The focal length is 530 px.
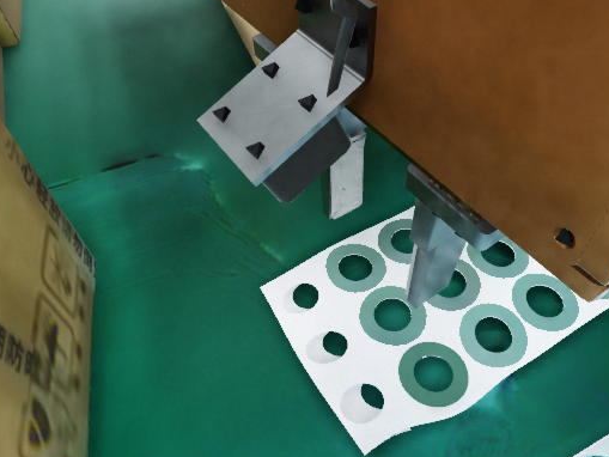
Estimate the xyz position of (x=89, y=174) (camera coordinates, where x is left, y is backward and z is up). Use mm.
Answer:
(139, -352, 35)

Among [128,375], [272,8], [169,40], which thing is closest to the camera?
[272,8]

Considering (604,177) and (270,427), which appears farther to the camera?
(270,427)

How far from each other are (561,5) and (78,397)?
24.2 centimetres

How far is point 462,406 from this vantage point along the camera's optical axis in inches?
9.13

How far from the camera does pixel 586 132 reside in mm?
78

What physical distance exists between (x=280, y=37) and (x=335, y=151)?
0.134ft

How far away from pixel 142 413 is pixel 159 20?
0.347 m

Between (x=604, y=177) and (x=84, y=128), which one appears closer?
(x=604, y=177)

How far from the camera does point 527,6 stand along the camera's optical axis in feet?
0.251

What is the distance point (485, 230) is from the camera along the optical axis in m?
0.117

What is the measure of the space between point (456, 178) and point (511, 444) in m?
0.163

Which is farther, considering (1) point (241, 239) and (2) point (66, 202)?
(2) point (66, 202)

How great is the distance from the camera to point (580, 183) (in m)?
0.083

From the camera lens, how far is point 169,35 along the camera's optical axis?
1.478 feet

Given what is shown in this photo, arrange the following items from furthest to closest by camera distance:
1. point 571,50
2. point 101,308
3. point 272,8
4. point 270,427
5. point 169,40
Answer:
point 169,40, point 101,308, point 270,427, point 272,8, point 571,50

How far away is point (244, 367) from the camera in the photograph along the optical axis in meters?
0.257

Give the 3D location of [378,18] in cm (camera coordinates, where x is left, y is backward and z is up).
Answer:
(-1.5, -10.7, 4.3)

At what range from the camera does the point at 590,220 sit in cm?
8.5

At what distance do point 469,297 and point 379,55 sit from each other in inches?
7.02

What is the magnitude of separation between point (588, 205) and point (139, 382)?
0.745 feet

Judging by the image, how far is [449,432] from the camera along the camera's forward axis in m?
0.229

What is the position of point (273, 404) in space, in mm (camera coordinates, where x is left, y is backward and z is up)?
(14, -244, -80)
